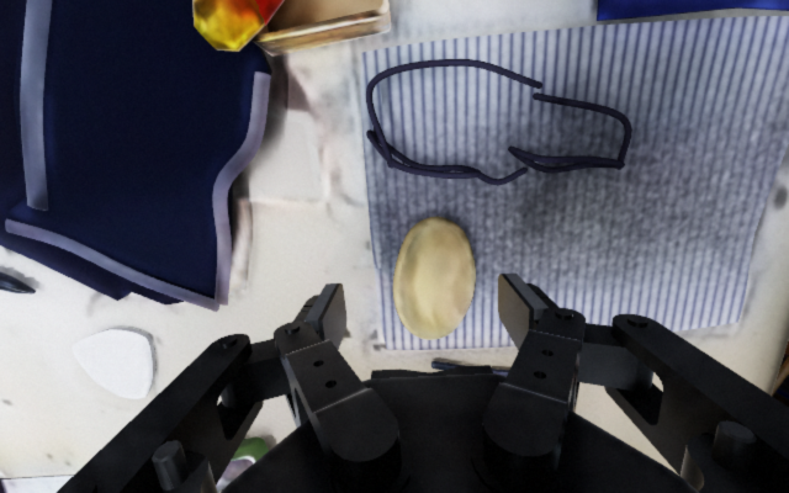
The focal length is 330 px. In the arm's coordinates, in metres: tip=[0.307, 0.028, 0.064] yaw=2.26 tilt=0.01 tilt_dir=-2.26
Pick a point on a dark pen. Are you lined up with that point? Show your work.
Dark pen: pixel (11, 285)
Spot straight below the gripper: (417, 269)
Gap right in the picture: about -0.246 m
Gap up in the picture: about 0.005 m, ignoring height (the point only appears below the landing spot because of the viewpoint)
Picture right, in the arm's axes = (cos(yaw), sin(yaw)) = (cos(2.26), sin(2.26)) = (-0.636, 0.772)
Picture up, in the arm's axes = (-sin(yaw), cos(yaw)) = (-0.772, -0.636)
Move = gap right * picture right + gap up * picture up = -0.246 * (-0.636, 0.772) + 0.005 * (-0.772, -0.636) = (0.153, -0.193) m
New position = tip + move = (0.307, 0.028) + (0.153, -0.193) = (0.460, -0.165) m
Length of the move = sqrt(0.153^2 + (-0.193)^2) = 0.246 m
Lined up (within 0.02 m)? 0.246 >= 0.02, so no
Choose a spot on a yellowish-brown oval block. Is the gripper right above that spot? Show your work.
Yellowish-brown oval block: pixel (445, 284)
Spot straight below the gripper: (417, 269)
Gap right in the picture: about 0.016 m
Gap up in the picture: about -0.009 m
Picture right, in the arm's axes = (cos(yaw), sin(yaw)) = (cos(2.26), sin(2.26)) = (-0.636, 0.772)
Picture up, in the arm's axes = (-sin(yaw), cos(yaw)) = (-0.772, -0.636)
Move = gap right * picture right + gap up * picture up = 0.016 * (-0.636, 0.772) + (-0.009) * (-0.772, -0.636) = (-0.003, 0.018) m
New position = tip + move = (0.307, 0.028) + (-0.003, 0.018) = (0.304, 0.046) m
Length of the move = sqrt((-0.003)^2 + 0.018^2) = 0.018 m
Lined up (within 0.02 m)? 0.018 < 0.02, so yes
